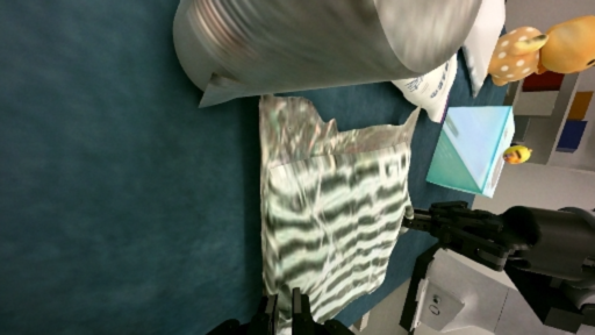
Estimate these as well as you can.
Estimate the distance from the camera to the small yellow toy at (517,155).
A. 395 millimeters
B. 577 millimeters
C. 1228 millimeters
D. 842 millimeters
A
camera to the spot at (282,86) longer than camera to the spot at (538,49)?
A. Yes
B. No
B
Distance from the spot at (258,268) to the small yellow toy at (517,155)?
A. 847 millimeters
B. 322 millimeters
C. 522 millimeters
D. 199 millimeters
C
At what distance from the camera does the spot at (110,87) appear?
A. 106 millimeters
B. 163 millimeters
A
